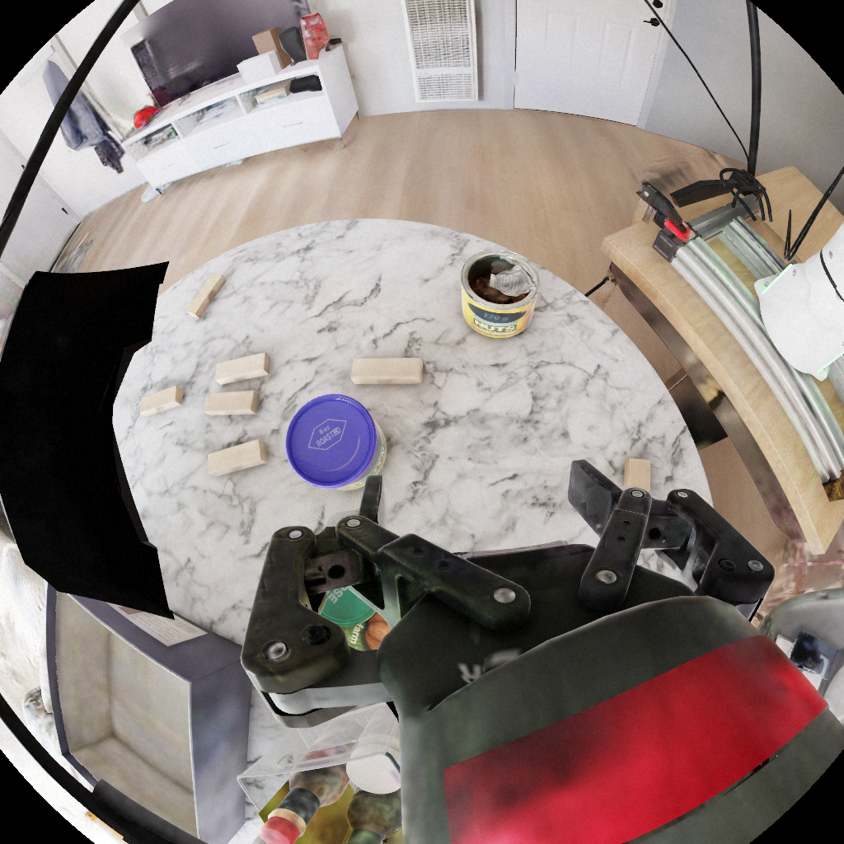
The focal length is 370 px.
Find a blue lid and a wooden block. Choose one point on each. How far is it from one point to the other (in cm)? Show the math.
Blue lid: pixel (313, 442), depth ≈ 32.1 cm
Wooden block: pixel (149, 401), depth ≈ 42.1 cm
Gap across the image ≈ 29.1 cm
Depth gap = 42.1 − 32.1 = 10.0 cm
Total distance = √(gap across the image² + depth gap²) = √(29.1² + 10.0²) = 30.8 cm
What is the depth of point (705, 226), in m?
0.427
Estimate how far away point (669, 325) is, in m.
0.473
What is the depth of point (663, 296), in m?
0.435
